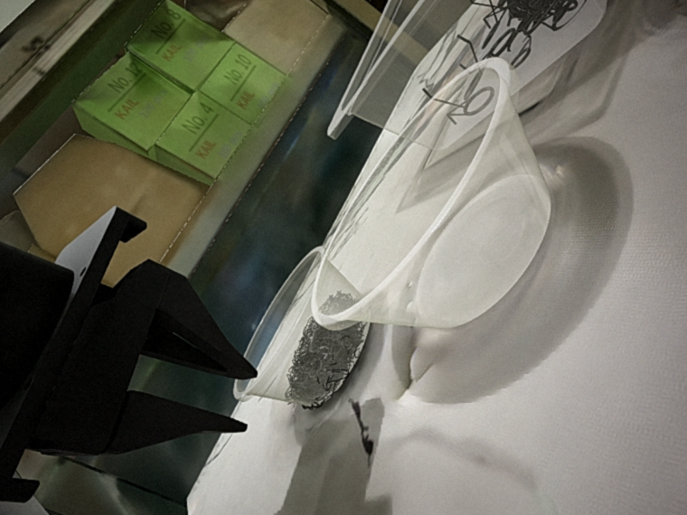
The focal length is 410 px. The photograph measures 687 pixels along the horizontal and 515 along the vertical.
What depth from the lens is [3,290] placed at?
0.423 ft

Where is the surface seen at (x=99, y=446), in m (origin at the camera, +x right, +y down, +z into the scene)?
(-0.079, 0.061, 0.133)

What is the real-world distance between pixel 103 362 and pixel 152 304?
0.026 metres

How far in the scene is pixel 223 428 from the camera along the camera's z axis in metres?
0.187

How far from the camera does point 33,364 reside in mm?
132

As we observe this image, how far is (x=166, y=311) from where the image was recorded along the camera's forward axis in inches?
6.37

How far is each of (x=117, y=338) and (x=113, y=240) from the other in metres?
0.037

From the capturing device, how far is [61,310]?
0.140 m

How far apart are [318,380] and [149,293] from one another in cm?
9.5

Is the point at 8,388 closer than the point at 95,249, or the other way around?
the point at 8,388

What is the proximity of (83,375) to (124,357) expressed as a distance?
0.014 meters

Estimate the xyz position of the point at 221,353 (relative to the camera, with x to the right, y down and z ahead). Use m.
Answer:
(-0.058, 0.045, 0.192)

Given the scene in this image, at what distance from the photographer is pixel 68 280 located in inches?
5.85

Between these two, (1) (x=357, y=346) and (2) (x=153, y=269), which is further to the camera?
(1) (x=357, y=346)

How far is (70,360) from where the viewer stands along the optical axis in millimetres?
133

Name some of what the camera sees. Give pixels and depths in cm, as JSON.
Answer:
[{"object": "clear bowl", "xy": [427, 248], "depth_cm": 11.1}]

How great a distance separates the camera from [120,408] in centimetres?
14.3
